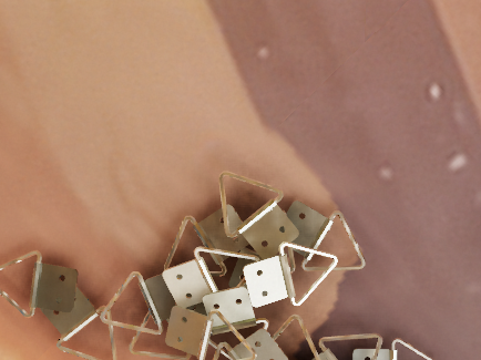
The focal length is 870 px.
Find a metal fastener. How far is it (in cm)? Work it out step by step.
Pixel: (256, 225)
Endpoints: (224, 223), (281, 200)
Size in pixels = √((281 − 224)² + (223 − 200)²) = 61 px
True size ≈ 1.9 cm
Distance = focal length × true size / size in pixels = 870 × 1.9 / 61 = 27.1 cm
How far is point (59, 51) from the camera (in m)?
0.27
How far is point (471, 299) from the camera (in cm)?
28.2
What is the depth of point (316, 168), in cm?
27.5
